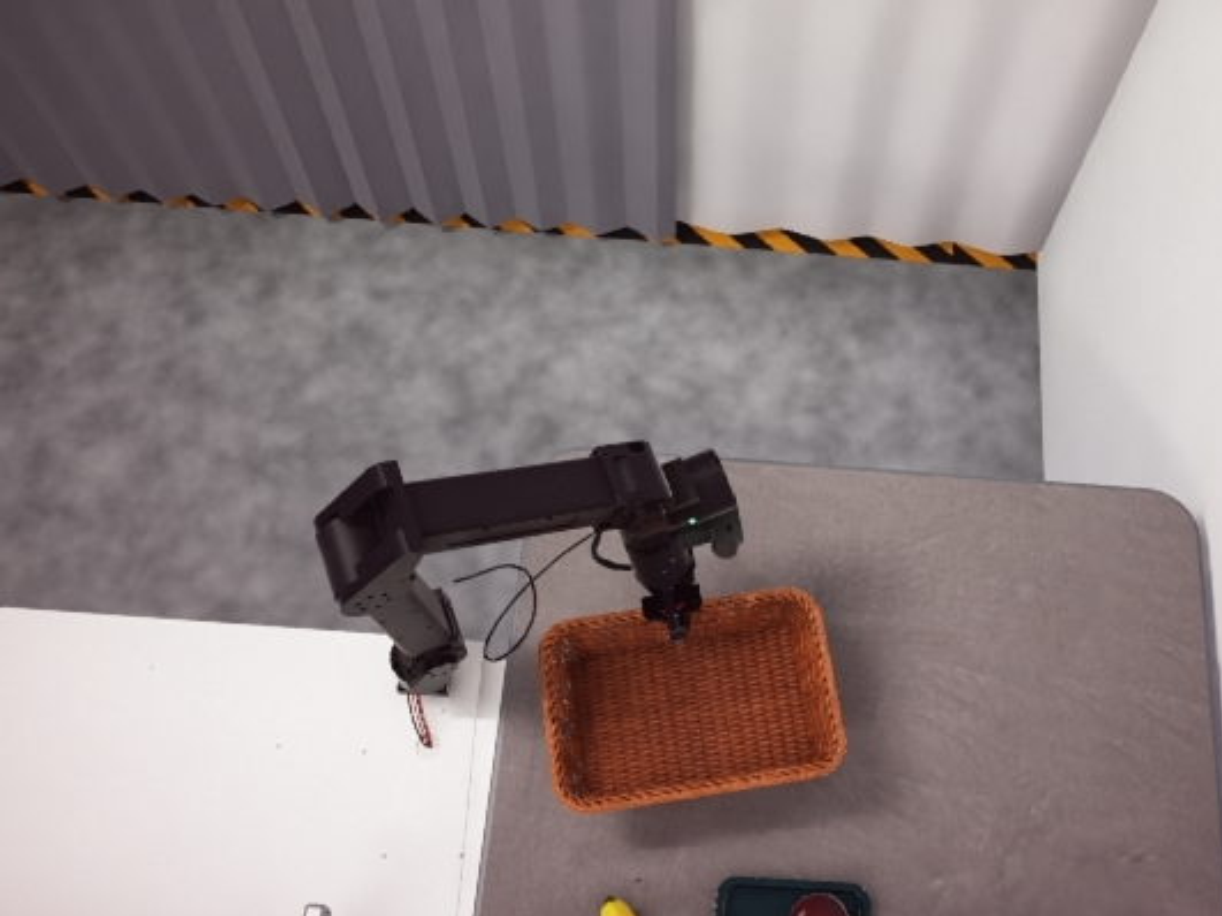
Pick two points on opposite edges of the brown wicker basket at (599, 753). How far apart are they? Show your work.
Actual span ~ 29.6 cm
Opposite edges: (545, 722), (832, 676)
Span in pixels = sqrt((832 - 545)**2 + (722 - 676)**2) = 291 px
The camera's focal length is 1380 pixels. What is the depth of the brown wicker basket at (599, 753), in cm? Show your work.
Distance = focal length * actual span / span in pixels = 1380 * 29.6 / 291 = 140.4 cm
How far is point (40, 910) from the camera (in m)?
1.398
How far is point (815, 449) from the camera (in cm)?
248.0
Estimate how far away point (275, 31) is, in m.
2.144
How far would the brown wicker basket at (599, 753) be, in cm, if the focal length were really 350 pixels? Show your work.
Distance = focal length * actual span / span in pixels = 350 * 29.6 / 291 = 35.6 cm
